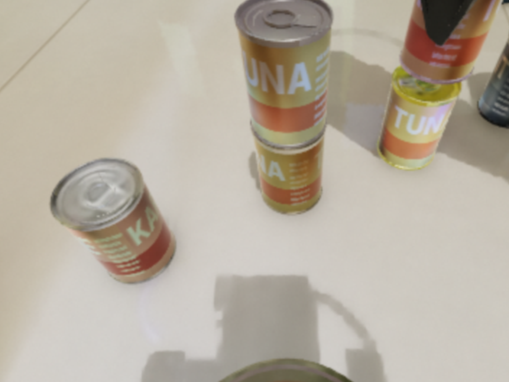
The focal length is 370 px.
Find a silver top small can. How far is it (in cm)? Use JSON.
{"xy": [107, 207], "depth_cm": 22.3}
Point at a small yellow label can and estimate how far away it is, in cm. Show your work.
Location: (428, 110)
Edges: (384, 113), (443, 129)
Apparent span = sqrt((443 - 384)^2 + (129 - 113)^2) = 61 px
True span ≈ 4.9 cm
Distance from the camera = focal length * true span / apparent span = 370 * 4.9 / 61 = 29.7 cm
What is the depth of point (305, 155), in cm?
25.6
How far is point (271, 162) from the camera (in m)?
0.263
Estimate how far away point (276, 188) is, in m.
0.285
